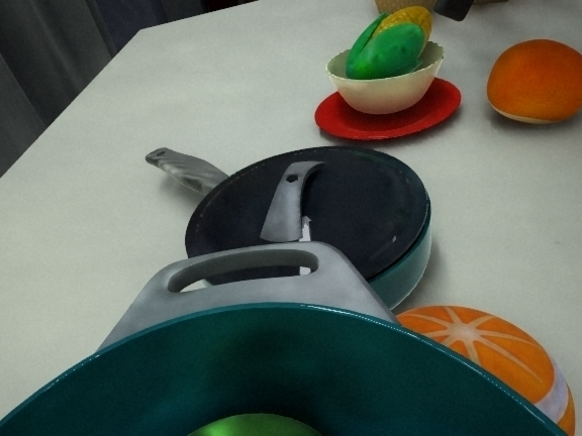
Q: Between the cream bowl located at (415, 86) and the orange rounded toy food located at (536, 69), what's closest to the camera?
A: The orange rounded toy food
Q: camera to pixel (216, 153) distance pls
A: 33.3 centimeters
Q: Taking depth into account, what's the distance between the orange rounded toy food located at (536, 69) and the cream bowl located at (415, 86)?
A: 6.8 centimeters
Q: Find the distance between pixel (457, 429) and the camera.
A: 8.5 centimeters
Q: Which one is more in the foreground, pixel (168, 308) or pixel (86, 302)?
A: Pixel (168, 308)
